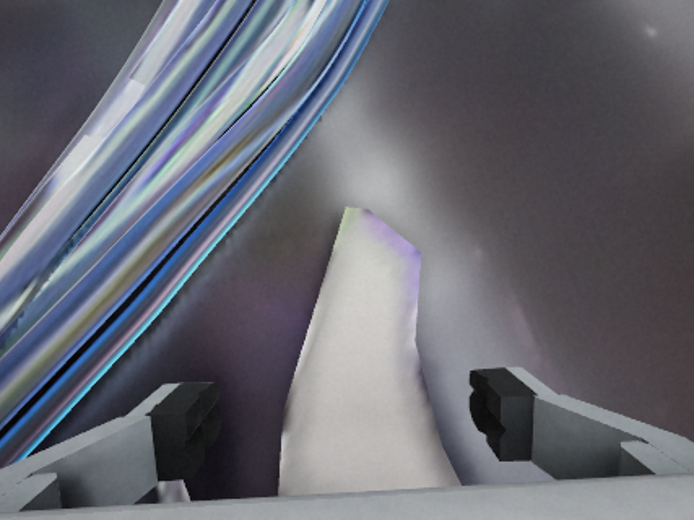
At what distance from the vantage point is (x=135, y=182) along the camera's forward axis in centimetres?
14.2

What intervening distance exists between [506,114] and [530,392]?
157 millimetres

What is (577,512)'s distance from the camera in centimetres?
3.1

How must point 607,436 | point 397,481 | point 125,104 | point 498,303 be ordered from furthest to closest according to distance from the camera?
point 125,104, point 498,303, point 397,481, point 607,436

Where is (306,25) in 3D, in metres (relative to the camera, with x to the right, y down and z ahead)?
(-0.025, -0.147, 0.173)

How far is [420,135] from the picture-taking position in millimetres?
156

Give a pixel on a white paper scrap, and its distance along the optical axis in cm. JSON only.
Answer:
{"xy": [356, 442], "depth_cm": 11.1}

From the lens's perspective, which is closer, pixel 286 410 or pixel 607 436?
pixel 607 436

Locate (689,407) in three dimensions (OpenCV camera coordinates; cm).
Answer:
(14.9, 6.4, 11.6)

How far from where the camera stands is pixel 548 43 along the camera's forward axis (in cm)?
17.5

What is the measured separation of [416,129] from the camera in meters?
0.157

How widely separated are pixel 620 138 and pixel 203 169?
0.759 feet

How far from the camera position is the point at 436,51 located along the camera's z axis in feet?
0.569

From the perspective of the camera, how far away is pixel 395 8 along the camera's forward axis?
18.4 centimetres

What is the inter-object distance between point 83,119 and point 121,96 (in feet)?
0.082

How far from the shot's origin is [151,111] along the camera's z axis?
15.5 cm

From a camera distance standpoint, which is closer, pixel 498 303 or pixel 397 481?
pixel 397 481

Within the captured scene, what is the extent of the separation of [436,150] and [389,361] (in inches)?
4.56
